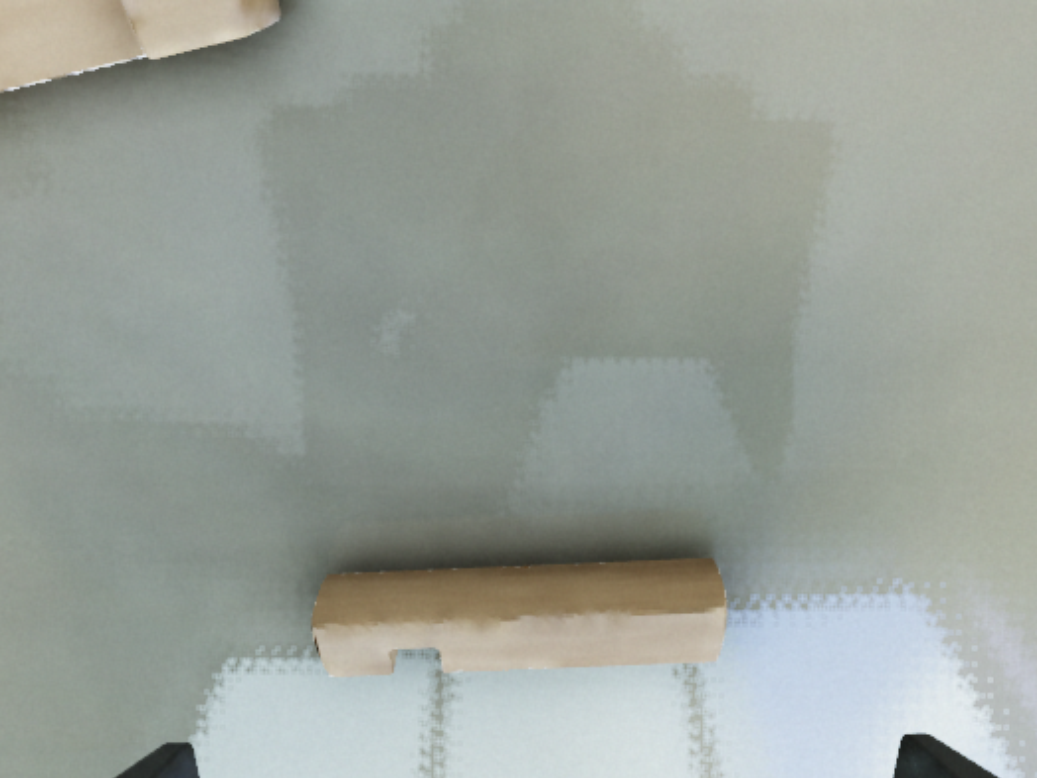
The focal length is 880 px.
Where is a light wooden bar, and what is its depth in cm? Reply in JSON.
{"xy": [693, 626], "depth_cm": 12.2}
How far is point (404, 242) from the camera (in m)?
0.104
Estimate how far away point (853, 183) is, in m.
0.101
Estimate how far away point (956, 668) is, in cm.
14.4
